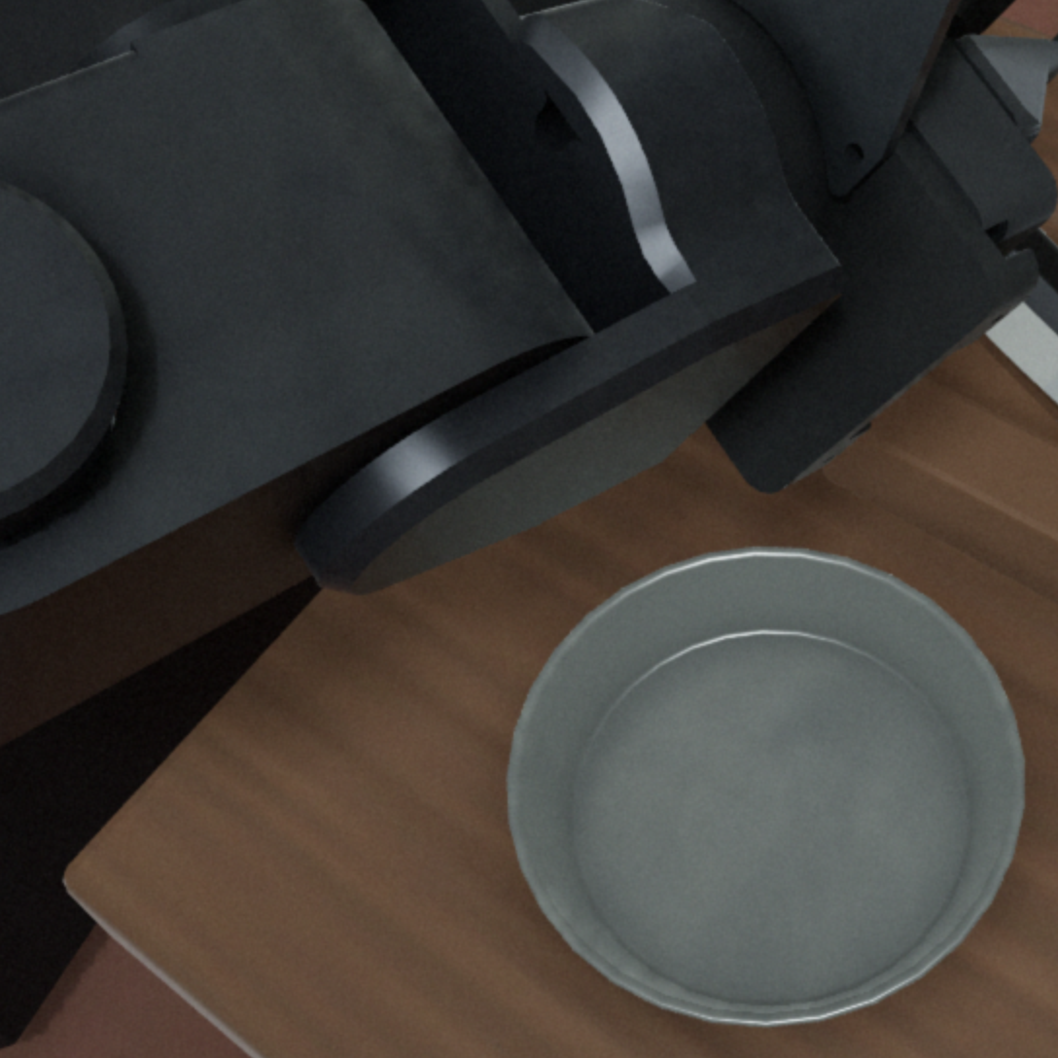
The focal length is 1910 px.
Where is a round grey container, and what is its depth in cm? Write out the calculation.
Position in the image: (685, 821)
Edges: (508, 786), (1024, 786)
Size in pixels = 1024 - 508 = 516 px
Actual size ≈ 9.9 cm
Distance = focal length × actual size / size in pixels = 1910 × 9.9 / 516 = 36.6 cm
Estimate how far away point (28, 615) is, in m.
0.203
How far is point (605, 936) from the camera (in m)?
0.366
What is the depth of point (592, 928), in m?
0.364
